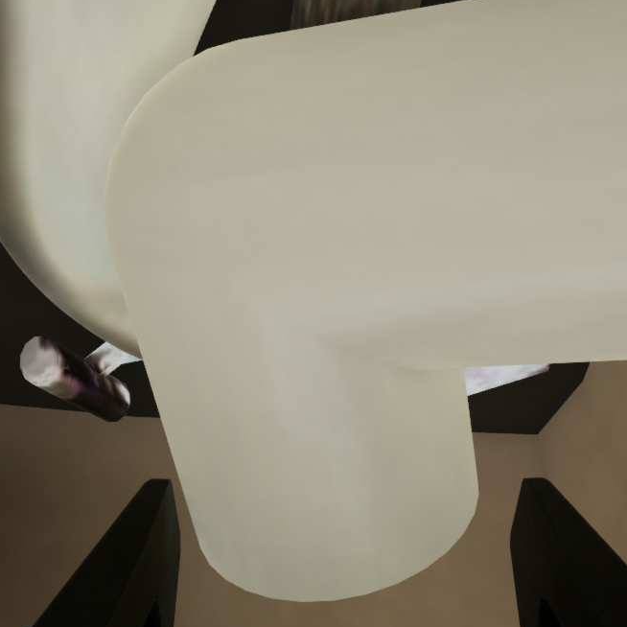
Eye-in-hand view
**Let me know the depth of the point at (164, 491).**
Approx. 10.1 cm

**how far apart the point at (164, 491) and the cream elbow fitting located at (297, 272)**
Approx. 4.2 cm

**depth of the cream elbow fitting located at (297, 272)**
Approx. 7.3 cm

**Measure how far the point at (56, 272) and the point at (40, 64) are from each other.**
Approx. 3.5 cm

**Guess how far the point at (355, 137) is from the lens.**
Approx. 6.9 cm

